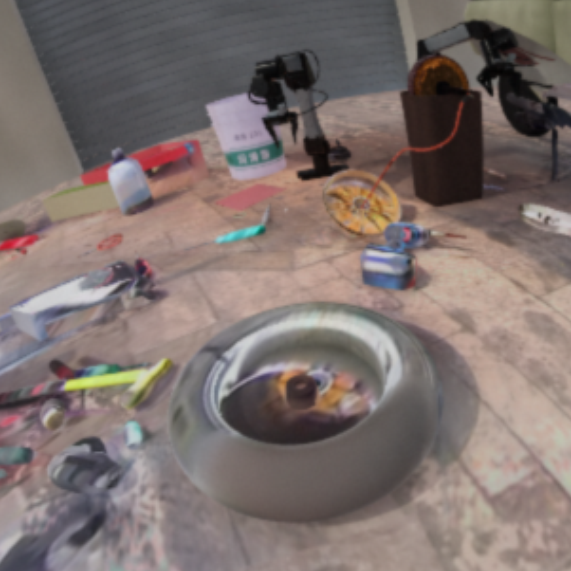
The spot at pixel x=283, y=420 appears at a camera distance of 0.602 m.
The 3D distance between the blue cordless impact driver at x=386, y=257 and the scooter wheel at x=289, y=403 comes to 0.418 m.
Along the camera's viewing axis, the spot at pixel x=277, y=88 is 1.286 m out.
